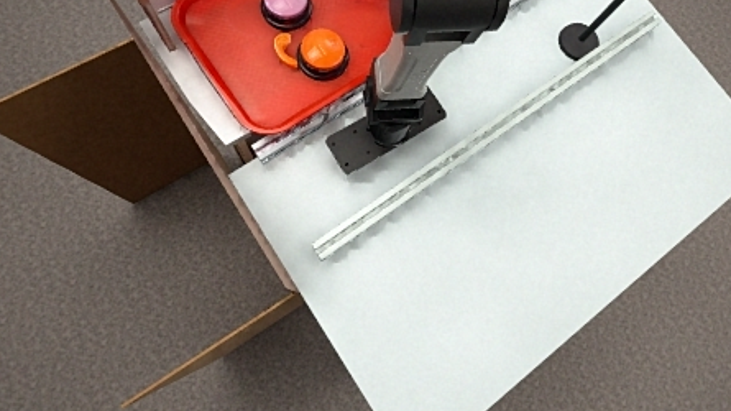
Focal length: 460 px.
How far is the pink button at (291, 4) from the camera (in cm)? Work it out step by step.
Physical span ~ 8.3 cm
Edge pixels: (261, 4), (312, 4)
Span in the image = 312 - 261 = 51 px
Depth = focal length * physical span / span in the image = 460 * 8.3 / 51 = 74.9 cm
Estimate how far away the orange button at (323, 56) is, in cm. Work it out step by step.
Physical span ~ 8.3 cm
Edge pixels: (304, 37), (341, 74)
Span in the image = sqrt((341 - 304)**2 + (74 - 37)**2) = 52 px
Depth = focal length * physical span / span in the image = 460 * 8.3 / 52 = 73.4 cm
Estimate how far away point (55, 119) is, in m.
0.879
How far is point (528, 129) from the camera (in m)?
0.823
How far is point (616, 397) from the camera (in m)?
1.424
